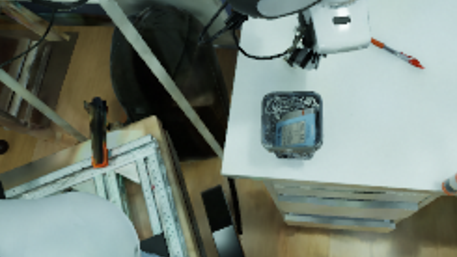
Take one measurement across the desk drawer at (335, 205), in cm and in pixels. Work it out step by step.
Real size ≈ 31.6 cm
Opposite edges: (278, 202), (415, 210)
Size in the image = sqrt((415 - 278)^2 + (210 - 202)^2) = 137 px
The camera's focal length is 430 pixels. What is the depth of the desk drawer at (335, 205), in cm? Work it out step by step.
Distance = focal length * real size / size in the image = 430 * 31.6 / 137 = 99.2 cm
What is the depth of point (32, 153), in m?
1.623
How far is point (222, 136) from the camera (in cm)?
150.1
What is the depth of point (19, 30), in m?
1.860
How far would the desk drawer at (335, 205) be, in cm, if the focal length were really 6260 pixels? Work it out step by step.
Distance = focal length * real size / size in the image = 6260 * 31.6 / 137 = 1443.9 cm
